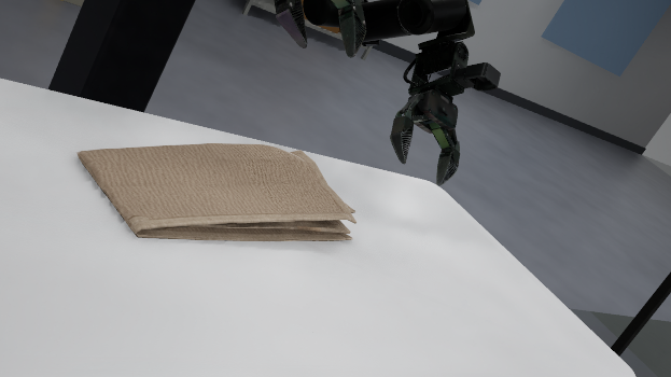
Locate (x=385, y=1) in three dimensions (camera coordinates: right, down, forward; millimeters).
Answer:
(93, -353, 1537)

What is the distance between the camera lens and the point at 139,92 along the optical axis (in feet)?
5.67

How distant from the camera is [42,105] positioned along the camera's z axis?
3.688 feet

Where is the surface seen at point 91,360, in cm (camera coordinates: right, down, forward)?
(-21.8, 15.3, 72.5)

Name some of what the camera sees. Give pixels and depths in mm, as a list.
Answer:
- folded brown towel (197, 181): 1085 mm

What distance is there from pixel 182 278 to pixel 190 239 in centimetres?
9.4

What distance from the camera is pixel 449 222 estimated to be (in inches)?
61.67

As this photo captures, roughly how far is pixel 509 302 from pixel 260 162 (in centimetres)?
49.2

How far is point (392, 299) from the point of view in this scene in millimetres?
1141

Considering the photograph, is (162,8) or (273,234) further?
(162,8)

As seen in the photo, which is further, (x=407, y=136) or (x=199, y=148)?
(x=407, y=136)

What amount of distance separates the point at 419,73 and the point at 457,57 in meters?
0.09

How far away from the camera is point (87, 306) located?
2.588 feet

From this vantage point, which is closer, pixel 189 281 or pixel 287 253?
pixel 189 281

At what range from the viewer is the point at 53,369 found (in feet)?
2.27

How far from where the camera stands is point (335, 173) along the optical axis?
1.48 meters

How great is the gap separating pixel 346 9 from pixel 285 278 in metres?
0.40

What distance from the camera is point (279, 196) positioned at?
45.54 inches
